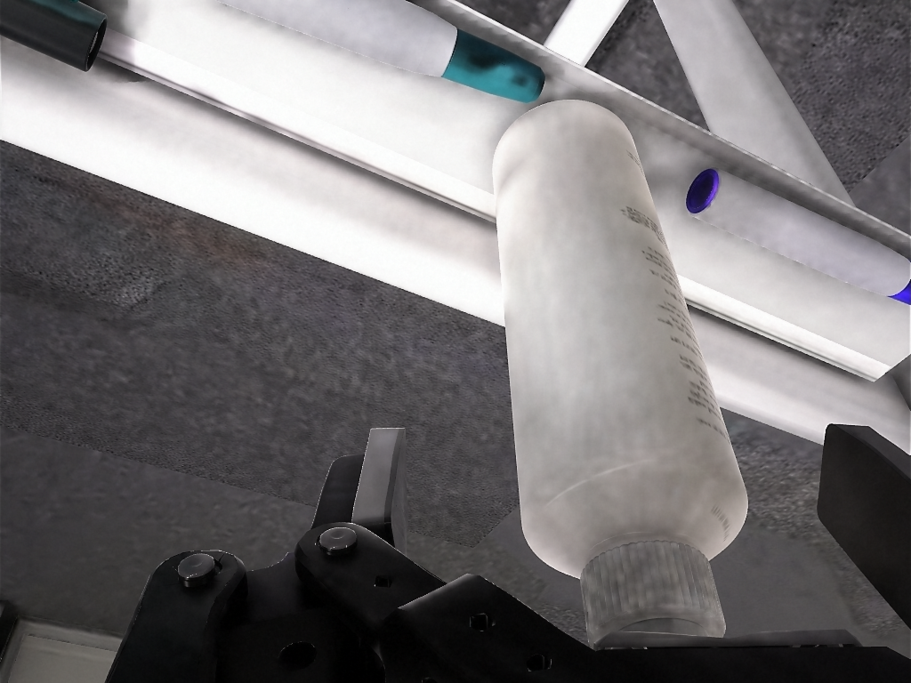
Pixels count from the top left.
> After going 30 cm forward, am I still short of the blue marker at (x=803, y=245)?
No.
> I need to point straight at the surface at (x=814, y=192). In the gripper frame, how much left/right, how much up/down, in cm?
9.2 cm right, 3.4 cm up.
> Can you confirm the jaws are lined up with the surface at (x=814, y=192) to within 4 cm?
No.
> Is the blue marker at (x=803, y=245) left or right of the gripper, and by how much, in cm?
9.0 cm right.
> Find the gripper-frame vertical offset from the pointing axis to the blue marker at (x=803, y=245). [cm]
1.6 cm up.
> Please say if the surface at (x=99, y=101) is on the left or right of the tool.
Left.
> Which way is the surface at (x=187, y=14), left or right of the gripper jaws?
Left.
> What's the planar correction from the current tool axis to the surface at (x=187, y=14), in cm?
11.0 cm left, 8.9 cm up.
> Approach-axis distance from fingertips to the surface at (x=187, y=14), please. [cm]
10.1 cm.
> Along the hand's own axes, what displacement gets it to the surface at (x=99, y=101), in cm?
13.7 cm left, 6.5 cm up, 9.5 cm forward.
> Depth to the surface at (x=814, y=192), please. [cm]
27.4 cm.
